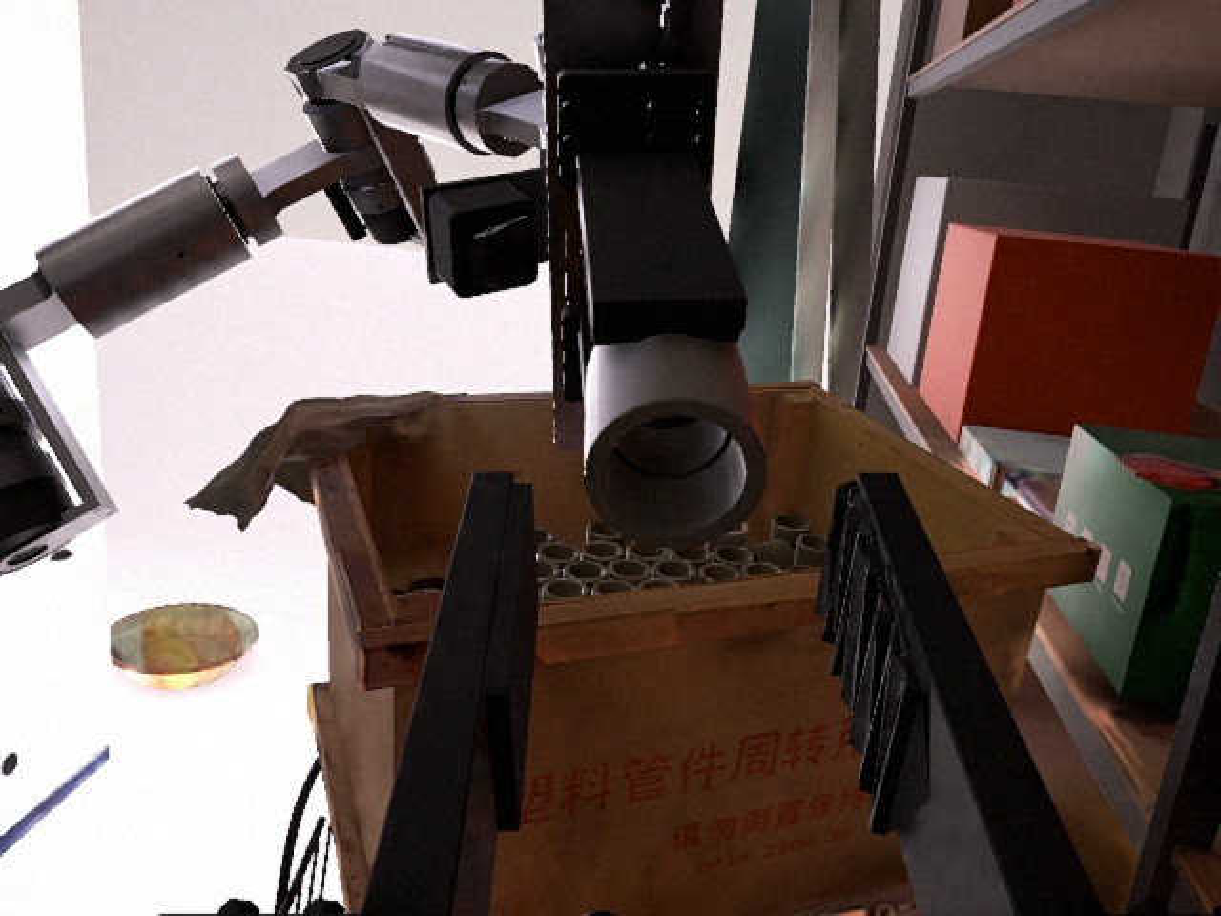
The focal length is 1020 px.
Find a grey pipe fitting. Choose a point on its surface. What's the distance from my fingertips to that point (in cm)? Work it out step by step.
Where the fingertips would meet: at (682, 547), depth ≈ 16.8 cm
Grey pipe fitting: at (670, 479), depth ≈ 20.0 cm
Forward = object depth - fingertip depth = 20.0 - 16.8 = 3.2 cm
Right of the fingertips ≈ 0.0 cm
Down from the fingertips ≈ -1.0 cm
Distance = √(forward² + right² + down²) = √(3.2² + 0.0² + (-1.0)²) = 3.4 cm
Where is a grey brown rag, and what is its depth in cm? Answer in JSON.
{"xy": [325, 424], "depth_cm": 65.8}
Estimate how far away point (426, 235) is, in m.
0.271
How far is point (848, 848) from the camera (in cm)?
62.4
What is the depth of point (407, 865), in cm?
10.2
